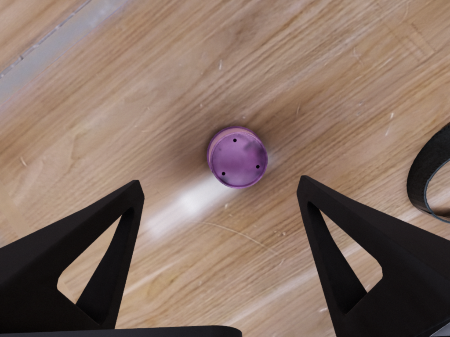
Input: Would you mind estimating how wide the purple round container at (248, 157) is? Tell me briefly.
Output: 4.9 centimetres or so.
